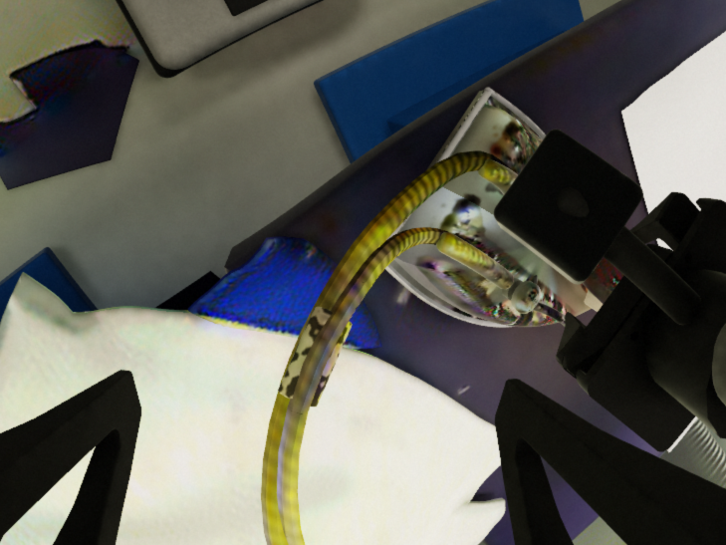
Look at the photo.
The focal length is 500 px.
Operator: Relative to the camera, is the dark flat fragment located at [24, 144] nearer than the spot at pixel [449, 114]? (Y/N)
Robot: N
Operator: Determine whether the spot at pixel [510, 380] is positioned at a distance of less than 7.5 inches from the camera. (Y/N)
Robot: Y
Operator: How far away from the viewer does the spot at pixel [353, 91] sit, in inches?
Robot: 39.3 inches
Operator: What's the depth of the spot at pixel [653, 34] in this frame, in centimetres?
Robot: 34.8 centimetres
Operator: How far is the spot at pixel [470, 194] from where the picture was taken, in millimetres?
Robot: 281 millimetres
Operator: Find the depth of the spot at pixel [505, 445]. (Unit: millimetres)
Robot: 111 millimetres
